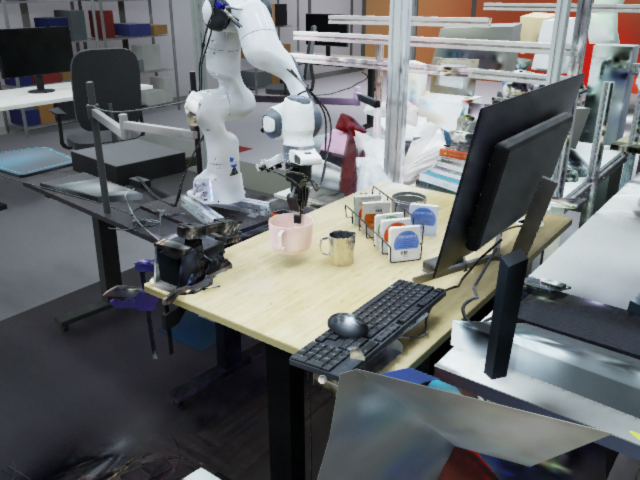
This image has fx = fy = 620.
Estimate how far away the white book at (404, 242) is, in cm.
184.2
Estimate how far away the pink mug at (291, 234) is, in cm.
171.9
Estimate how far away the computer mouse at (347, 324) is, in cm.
133.1
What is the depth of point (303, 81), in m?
1.831
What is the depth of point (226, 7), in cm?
177.7
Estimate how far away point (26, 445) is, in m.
2.179
